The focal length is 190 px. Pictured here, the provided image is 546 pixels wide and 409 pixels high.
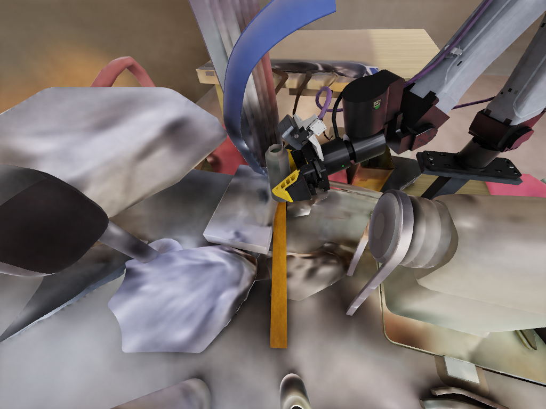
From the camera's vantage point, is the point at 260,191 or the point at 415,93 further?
the point at 260,191

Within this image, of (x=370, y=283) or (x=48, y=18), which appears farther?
(x=48, y=18)

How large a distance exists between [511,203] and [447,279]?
86mm

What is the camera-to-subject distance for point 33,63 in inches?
39.39

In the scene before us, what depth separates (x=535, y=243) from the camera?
5.50 inches

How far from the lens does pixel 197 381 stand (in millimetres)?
245

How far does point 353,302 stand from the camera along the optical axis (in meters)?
0.266

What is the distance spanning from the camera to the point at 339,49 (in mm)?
952

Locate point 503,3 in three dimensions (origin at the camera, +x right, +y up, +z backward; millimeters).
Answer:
(257, 225, -207)

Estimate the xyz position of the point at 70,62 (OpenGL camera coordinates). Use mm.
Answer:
(-1246, 876, -1138)

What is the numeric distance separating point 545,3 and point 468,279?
31.5 centimetres

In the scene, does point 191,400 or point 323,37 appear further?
point 323,37

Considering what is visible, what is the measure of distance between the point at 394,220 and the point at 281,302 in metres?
0.218

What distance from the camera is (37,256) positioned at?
16.7 centimetres

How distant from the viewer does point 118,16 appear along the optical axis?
1.345 metres

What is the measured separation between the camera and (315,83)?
0.789 metres

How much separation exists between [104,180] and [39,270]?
202 mm
